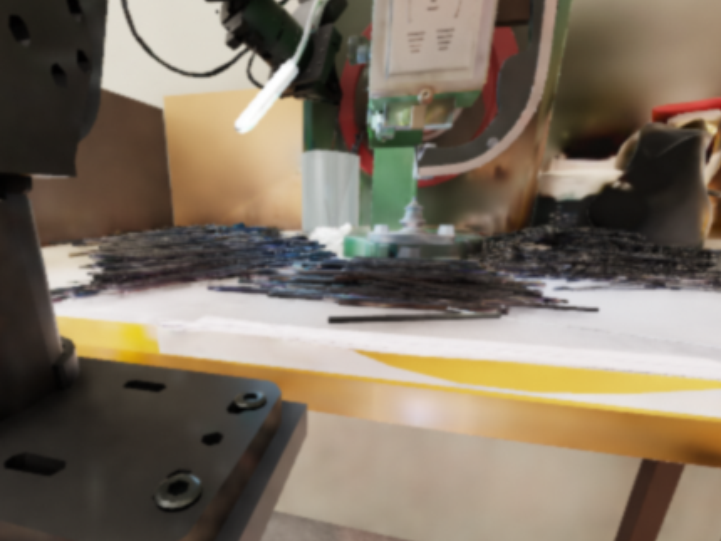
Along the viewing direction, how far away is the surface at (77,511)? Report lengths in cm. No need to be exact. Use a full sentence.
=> The surface at (77,511) has a depth from the camera of 6 centimetres.
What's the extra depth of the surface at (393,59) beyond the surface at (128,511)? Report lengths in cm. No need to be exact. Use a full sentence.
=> Along the optical axis, the surface at (393,59) is offset behind the surface at (128,511) by 29 centimetres.
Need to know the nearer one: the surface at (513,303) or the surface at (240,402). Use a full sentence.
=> Out of the surface at (513,303) and the surface at (240,402), closest to the camera is the surface at (240,402).
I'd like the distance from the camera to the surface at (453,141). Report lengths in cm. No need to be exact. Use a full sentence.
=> The camera is separated from the surface at (453,141) by 68 centimetres.
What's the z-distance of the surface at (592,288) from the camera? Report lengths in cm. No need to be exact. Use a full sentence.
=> By my estimate, the surface at (592,288) is 32 centimetres from the camera.
